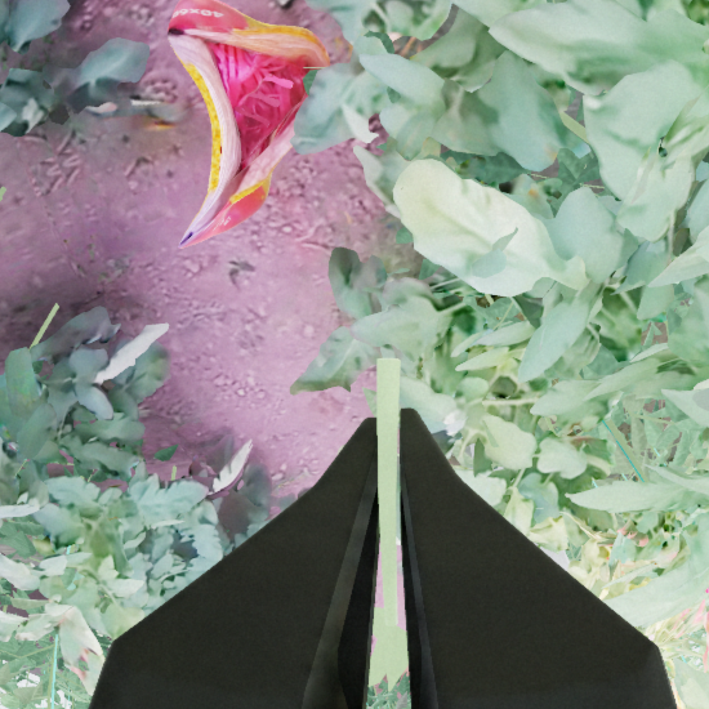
Query: I'm trying to tell which is farther from the camera, the tomato plant at pixel (459,217) or the point at (406,438). Use a full sentence.
Result: Between the tomato plant at pixel (459,217) and the point at (406,438), the greater distance from the camera belongs to the tomato plant at pixel (459,217).
Query: Compare the depth of the point at (642,166) and the small green side shoot at pixel (395,637). Which is farther? Use a full sentence.
Result: Between the point at (642,166) and the small green side shoot at pixel (395,637), the one lying at greater depth is the point at (642,166).
Query: How much distance separates the camera from the point at (700,473)? Use a full sentence.
Result: The point at (700,473) has a depth from the camera of 34.8 centimeters.
Query: Find the distance between the point at (539,261) and the camera. Use a full sentence.
Result: Judging by eye, the point at (539,261) is 32.4 centimeters from the camera.
Query: What is the range offset of the point at (76,514) behind the point at (681,80)? Use a full sentence.
Result: With the point at (681,80) set to zero depth, the point at (76,514) sits at 49.6 centimeters.
